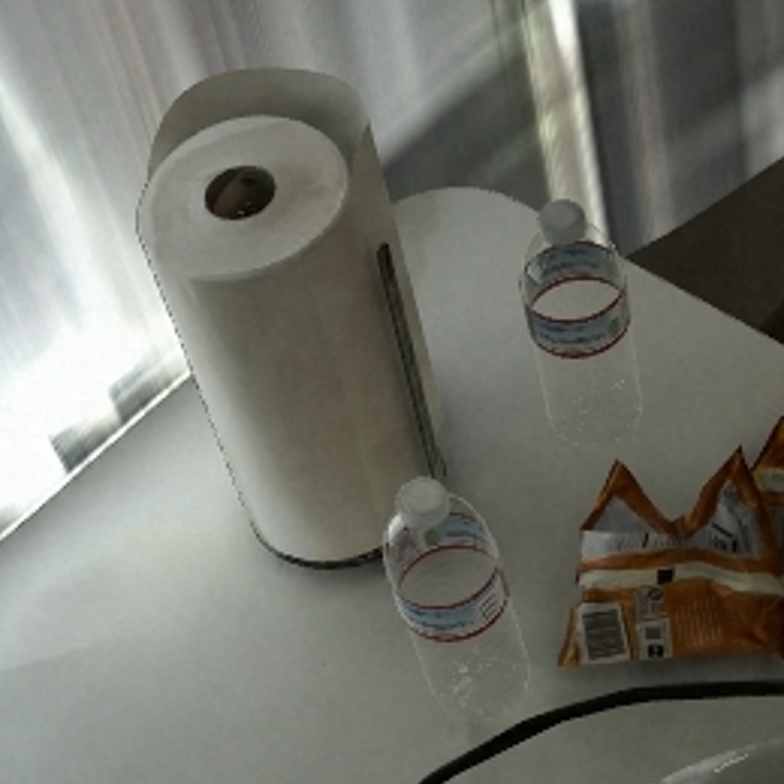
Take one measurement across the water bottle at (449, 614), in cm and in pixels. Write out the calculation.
Physical size ≈ 6.1 cm
Edges: (408, 630), (509, 592)
Apparent size = √((509 - 408)² + (630 - 592)²) = 108 px
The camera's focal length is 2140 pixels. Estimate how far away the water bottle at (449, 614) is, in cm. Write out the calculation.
Depth = focal length · physical size / apparent size = 2140 · 6.1 / 108 = 120.9 cm
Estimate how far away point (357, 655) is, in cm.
133.5
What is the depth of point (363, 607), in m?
1.356
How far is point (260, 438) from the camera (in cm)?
127.1
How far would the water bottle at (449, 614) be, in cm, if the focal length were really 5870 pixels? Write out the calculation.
Depth = focal length · physical size / apparent size = 5870 · 6.1 / 108 = 331.5 cm
